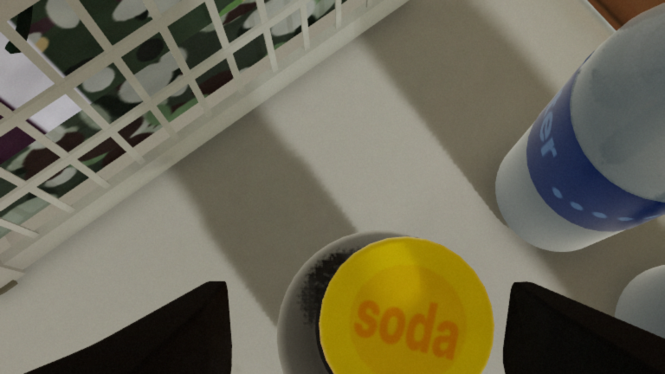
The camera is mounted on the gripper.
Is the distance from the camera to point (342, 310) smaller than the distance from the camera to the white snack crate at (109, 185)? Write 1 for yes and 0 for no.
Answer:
1
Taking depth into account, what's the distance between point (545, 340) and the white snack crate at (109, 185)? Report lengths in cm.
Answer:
23 cm
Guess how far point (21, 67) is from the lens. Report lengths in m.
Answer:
0.19 m
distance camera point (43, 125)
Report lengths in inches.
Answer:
9 in
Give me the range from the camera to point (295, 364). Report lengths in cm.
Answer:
15 cm
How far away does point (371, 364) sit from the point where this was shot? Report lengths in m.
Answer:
0.10 m
